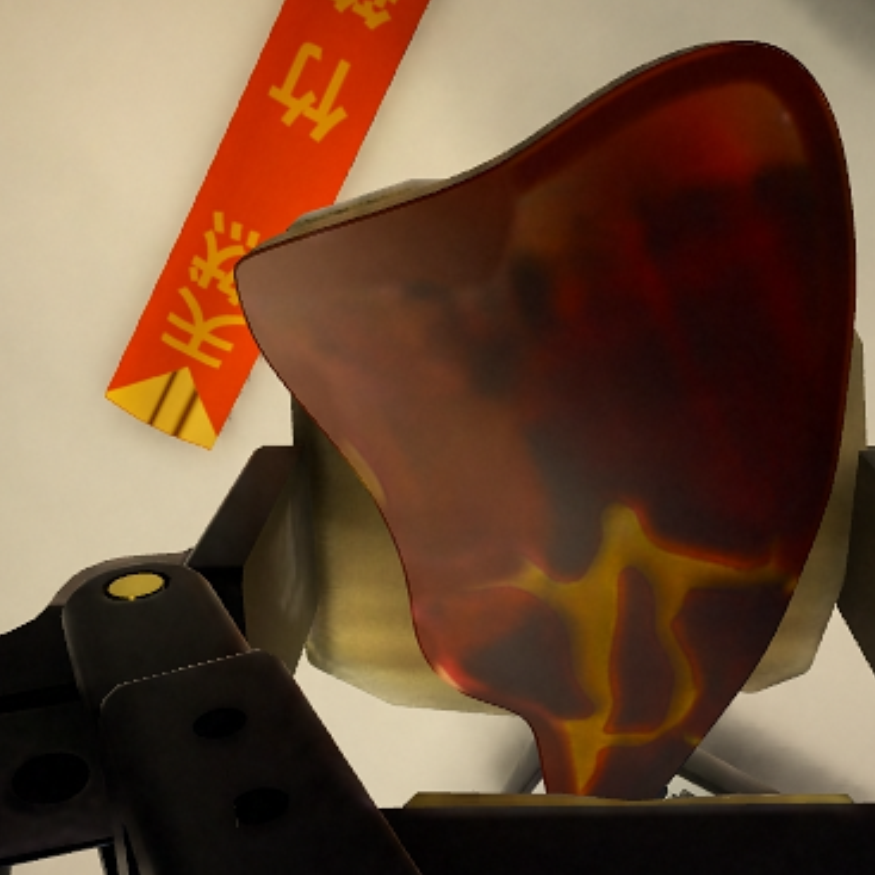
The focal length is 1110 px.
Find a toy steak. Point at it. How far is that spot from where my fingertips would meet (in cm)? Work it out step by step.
Where the fingertips would meet: at (573, 496), depth: about 14.7 cm
Toy steak: at (547, 485), depth: about 12.4 cm
Ahead = object depth - fingertip depth = 12.4 - 14.7 = -2.3 cm
Right of the fingertips: about -0.4 cm
Down from the fingertips: about -0.3 cm
Straight-line distance = sqrt(ahead^2 + right^2 + down^2) = sqrt((-2.3)^2 + (-0.4)^2 + (-0.3)^2) = 2.4 cm
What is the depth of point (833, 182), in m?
0.114
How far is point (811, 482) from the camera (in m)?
0.124
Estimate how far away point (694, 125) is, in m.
0.112
